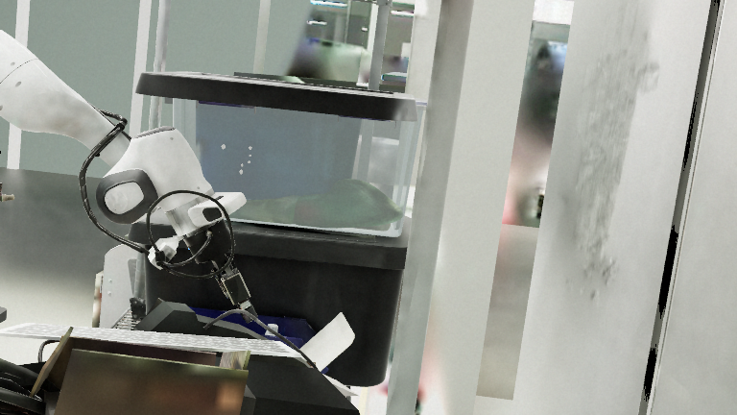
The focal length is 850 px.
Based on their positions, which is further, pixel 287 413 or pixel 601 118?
pixel 601 118

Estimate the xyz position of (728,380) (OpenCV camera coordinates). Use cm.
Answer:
(57.8, 27.8, 136.8)

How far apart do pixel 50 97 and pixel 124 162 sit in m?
0.159

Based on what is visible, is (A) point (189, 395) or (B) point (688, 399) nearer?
(A) point (189, 395)

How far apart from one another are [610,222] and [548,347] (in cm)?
49.6

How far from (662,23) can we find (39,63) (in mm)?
1225

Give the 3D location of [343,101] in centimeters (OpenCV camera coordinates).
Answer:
(-4.6, -19.2, 154.8)

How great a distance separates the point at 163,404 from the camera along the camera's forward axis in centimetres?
72.0

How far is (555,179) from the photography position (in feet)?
7.903

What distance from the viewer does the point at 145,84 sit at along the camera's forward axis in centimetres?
156.7

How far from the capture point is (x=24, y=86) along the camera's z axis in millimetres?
1365

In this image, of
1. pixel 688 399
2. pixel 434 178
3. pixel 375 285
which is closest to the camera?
pixel 434 178

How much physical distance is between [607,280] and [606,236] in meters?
0.107

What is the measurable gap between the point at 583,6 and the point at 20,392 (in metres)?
1.912

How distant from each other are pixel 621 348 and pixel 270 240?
0.786 m

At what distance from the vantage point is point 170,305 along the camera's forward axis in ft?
3.543

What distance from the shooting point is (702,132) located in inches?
61.03

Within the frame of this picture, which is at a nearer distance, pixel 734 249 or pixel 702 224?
pixel 734 249

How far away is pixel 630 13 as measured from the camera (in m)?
1.969

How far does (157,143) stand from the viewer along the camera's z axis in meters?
1.371

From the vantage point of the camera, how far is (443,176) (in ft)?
2.261

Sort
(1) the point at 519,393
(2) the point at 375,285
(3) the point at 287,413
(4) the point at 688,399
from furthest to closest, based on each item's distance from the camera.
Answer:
1. (1) the point at 519,393
2. (2) the point at 375,285
3. (4) the point at 688,399
4. (3) the point at 287,413

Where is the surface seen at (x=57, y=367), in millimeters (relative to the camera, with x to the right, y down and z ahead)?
(-291, 149, 797)
